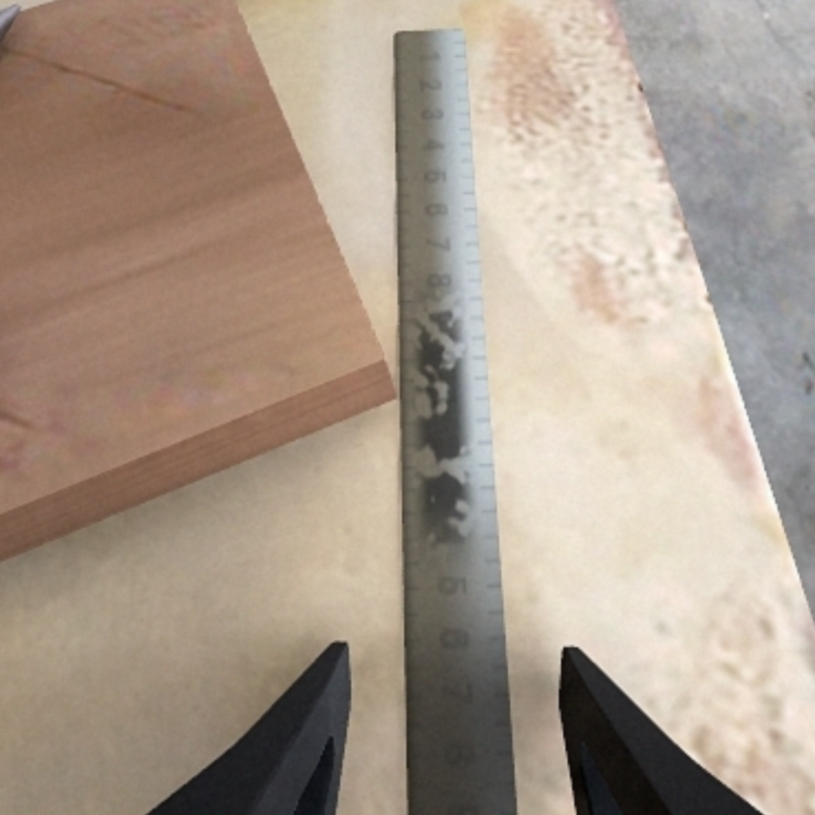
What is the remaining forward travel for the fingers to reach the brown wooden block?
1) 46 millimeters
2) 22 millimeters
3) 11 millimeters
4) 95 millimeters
3
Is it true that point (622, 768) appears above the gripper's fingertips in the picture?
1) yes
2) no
2
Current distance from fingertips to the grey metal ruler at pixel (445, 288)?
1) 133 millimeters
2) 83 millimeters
2
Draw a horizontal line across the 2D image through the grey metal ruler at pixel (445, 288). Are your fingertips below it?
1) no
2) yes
2
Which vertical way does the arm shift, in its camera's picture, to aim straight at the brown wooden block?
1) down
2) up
2
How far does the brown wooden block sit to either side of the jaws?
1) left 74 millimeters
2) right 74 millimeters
1
